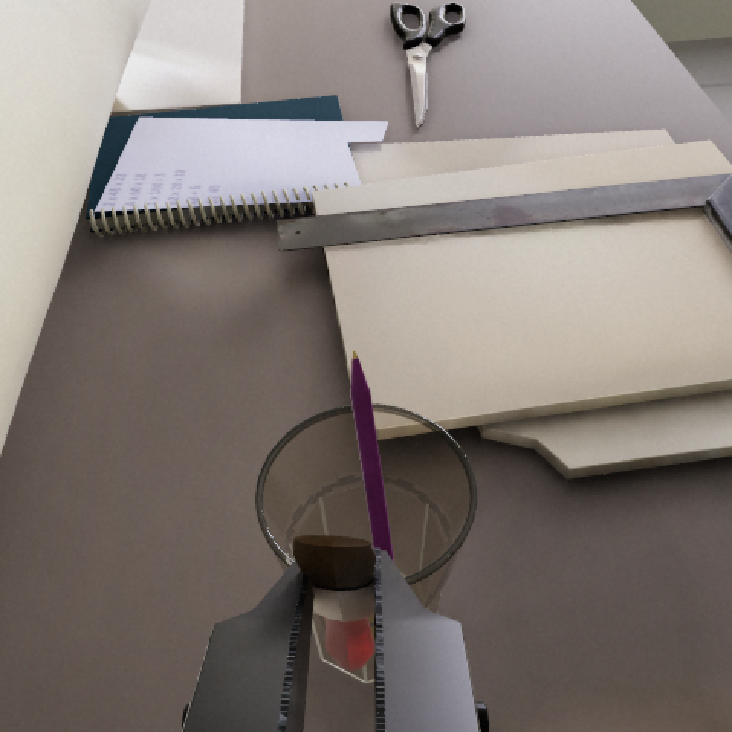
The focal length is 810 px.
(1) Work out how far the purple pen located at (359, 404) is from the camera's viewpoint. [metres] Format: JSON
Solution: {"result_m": 0.340}
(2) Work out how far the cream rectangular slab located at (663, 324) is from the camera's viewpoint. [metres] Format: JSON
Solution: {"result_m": 0.519}
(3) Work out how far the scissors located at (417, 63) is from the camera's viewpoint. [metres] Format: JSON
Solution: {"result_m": 0.790}
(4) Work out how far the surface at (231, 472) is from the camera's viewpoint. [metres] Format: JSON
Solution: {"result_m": 0.476}
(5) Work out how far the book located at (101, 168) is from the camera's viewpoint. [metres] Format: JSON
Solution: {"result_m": 0.664}
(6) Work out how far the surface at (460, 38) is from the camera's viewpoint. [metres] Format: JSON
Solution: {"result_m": 0.836}
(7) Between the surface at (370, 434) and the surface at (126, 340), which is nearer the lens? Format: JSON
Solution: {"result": "surface at (370, 434)"}
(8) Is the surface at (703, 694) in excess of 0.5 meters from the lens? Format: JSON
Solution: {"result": false}
